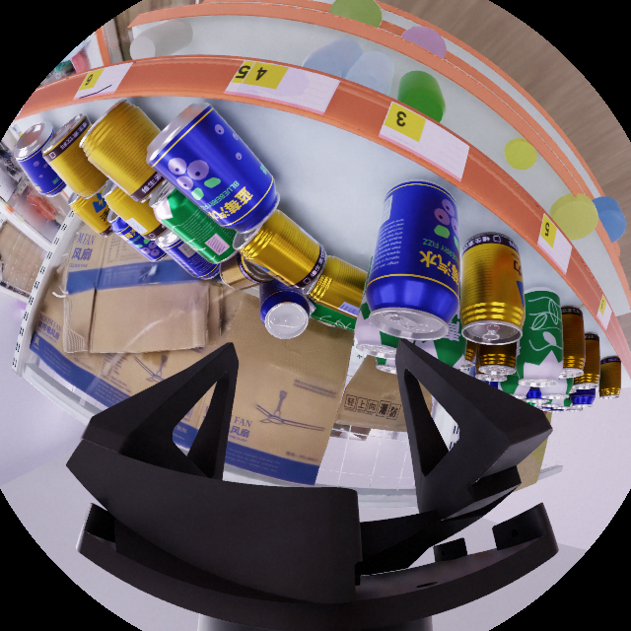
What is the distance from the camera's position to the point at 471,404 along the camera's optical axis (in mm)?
53

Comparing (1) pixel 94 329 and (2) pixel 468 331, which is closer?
(2) pixel 468 331

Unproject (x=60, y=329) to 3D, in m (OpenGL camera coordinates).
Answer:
(-0.474, -0.027, -0.286)

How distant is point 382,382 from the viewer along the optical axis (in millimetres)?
405

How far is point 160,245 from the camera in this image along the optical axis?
268 mm

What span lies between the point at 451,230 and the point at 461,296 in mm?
79

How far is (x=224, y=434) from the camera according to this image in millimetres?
95

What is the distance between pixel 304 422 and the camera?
0.349 meters

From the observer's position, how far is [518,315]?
0.155 metres

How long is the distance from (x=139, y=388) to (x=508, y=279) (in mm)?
480

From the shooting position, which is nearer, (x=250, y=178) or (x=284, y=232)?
(x=250, y=178)

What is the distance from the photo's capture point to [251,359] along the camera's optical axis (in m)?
0.362

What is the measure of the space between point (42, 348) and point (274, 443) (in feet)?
1.559

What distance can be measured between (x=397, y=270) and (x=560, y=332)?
0.243m

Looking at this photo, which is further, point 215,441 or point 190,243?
point 190,243

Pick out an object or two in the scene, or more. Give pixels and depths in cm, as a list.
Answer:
- gold can (275, 235): 23.0 cm
- blue can (207, 140): 12.8 cm

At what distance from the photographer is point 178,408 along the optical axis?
6.4 cm

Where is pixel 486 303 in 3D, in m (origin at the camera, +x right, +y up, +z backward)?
(0.137, 0.010, -0.167)
